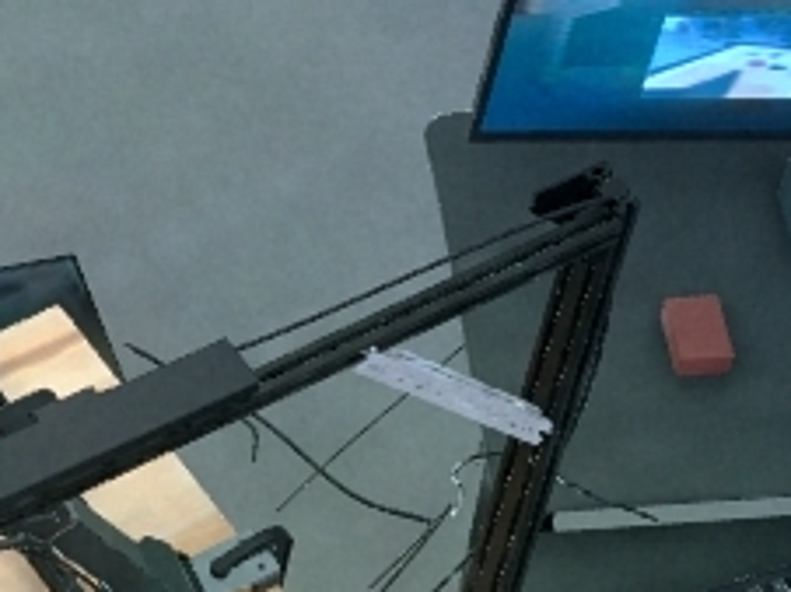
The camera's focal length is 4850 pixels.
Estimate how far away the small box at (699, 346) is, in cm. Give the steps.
Real size ~ 7.5 cm
Endpoints: (687, 297), (706, 374)
Size in the image = sqrt((706 - 687)**2 + (374 - 297)**2) = 79 px
Depth = focal length * real size / size in the image = 4850 * 7.5 / 79 = 460.4 cm
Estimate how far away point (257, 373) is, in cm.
316.6
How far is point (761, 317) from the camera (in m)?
4.452
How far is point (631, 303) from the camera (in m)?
4.453
